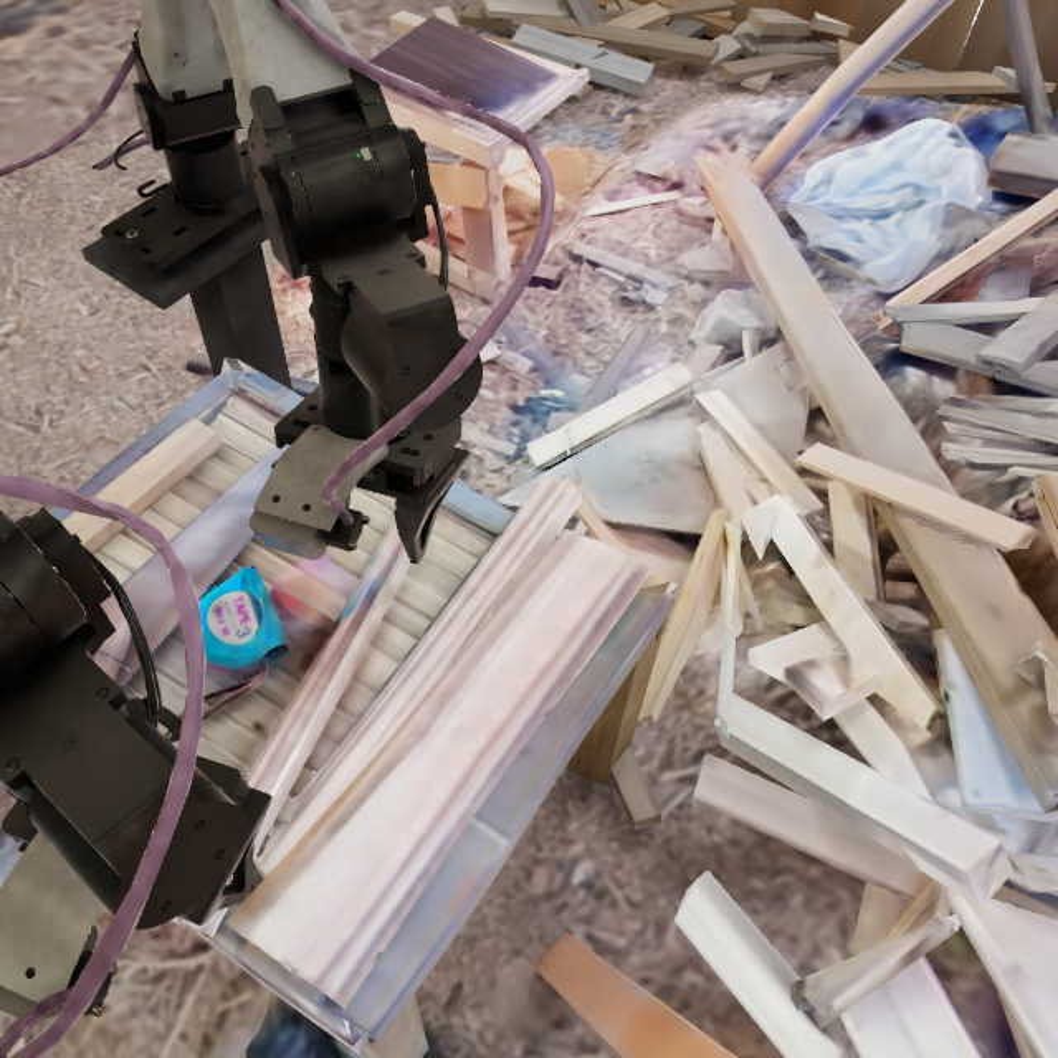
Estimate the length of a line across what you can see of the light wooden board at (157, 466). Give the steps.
True size ~ 3.2 cm
Opposite edges: (147, 454), (174, 487)
Size in the image = sqrt((174 - 147)**2 + (487 - 454)**2) = 43 px
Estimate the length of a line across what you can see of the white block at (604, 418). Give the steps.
True size ~ 22.9 cm
Opposite edges: (524, 462), (690, 372)
Size in the image = sqrt((690 - 524)**2 + (462 - 372)**2) = 189 px
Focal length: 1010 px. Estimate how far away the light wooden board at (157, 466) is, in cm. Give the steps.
Distance = focal length * true size / size in the image = 1010 * 3.2 / 43 = 75.2 cm
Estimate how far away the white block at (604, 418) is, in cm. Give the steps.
Distance = focal length * true size / size in the image = 1010 * 22.9 / 189 = 122.4 cm
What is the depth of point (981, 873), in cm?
70.0
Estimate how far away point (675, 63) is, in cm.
181.4
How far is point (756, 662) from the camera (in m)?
0.941
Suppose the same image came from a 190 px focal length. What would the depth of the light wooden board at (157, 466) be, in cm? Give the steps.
Distance = focal length * true size / size in the image = 190 * 3.2 / 43 = 14.1 cm
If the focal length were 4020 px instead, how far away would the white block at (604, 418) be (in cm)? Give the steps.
Distance = focal length * true size / size in the image = 4020 * 22.9 / 189 = 487.1 cm
